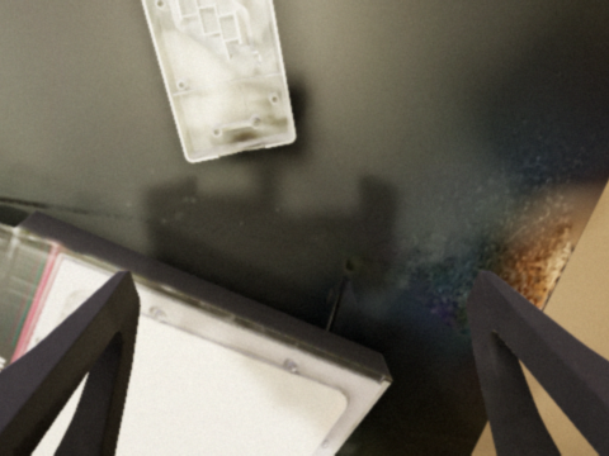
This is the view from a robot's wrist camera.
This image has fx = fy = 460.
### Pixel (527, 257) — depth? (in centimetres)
31.0cm

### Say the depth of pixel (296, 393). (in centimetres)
29.1cm

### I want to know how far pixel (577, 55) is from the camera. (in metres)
0.261m

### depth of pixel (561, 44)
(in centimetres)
25.8cm

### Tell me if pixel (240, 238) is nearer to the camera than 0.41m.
yes

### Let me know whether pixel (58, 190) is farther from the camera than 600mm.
no

